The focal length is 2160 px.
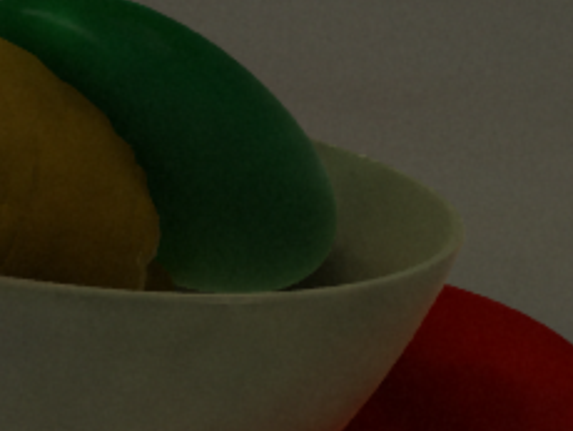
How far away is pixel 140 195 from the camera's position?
0.207 m

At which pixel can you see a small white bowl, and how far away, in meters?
(242,392), 0.198 meters

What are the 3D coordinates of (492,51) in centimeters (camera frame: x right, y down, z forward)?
(4.2, -3.3, 43.9)

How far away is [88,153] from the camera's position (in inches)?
7.83

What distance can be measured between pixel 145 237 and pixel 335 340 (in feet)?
0.073

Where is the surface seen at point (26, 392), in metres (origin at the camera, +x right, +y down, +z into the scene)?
(-0.023, 0.016, 0.192)

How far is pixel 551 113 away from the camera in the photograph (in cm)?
39.5

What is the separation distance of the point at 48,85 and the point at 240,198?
0.026 metres

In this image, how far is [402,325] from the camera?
210 mm

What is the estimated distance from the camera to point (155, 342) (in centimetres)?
19.0

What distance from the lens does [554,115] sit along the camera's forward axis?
39.4cm

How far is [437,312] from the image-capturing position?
269mm

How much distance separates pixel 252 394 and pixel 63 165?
0.027 metres

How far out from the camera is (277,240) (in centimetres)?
22.5
